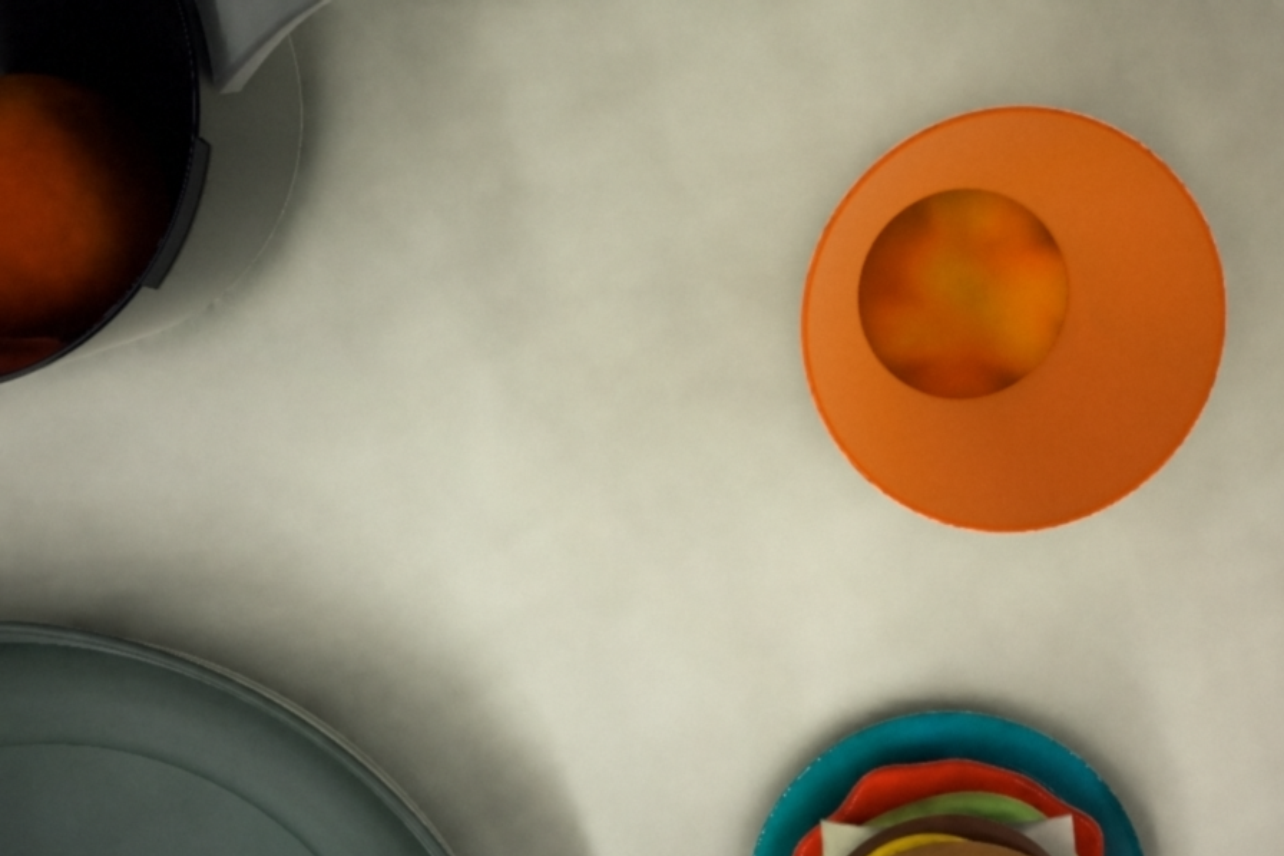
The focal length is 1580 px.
The orange cup @ x=945, y=347 measures 0.079m across.
